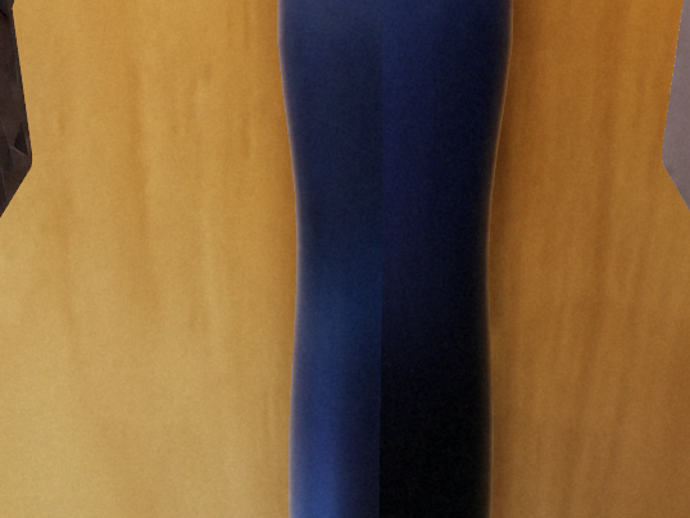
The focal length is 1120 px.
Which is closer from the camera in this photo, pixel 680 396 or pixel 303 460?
pixel 303 460

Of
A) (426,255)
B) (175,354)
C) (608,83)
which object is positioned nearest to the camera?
(426,255)

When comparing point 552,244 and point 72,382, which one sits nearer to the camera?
point 552,244

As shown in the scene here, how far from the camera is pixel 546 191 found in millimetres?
183

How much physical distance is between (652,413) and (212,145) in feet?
0.29

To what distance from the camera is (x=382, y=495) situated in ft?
0.53

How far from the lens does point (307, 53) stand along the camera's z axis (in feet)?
0.49

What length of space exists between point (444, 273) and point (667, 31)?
5.3 cm

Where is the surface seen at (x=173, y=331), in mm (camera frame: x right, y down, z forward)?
(-31, 13, 200)

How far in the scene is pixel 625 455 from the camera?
0.20 metres

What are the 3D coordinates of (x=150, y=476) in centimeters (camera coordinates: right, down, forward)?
(-3.7, 4.1, 21.1)

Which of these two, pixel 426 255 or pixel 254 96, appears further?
pixel 254 96

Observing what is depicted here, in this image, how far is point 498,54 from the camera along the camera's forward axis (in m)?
0.15

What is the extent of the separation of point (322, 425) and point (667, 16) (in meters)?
0.08

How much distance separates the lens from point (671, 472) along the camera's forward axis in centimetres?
19.6

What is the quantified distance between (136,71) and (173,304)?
42 mm

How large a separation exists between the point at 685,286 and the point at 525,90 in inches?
1.66

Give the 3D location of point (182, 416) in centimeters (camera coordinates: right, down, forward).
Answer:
(-3.0, 2.9, 20.6)

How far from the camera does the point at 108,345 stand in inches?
7.99

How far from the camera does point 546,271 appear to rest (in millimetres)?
187

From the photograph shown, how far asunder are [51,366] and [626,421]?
0.10 metres

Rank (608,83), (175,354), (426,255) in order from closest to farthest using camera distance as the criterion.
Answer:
(426,255), (608,83), (175,354)

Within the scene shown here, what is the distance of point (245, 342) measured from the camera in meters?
0.20
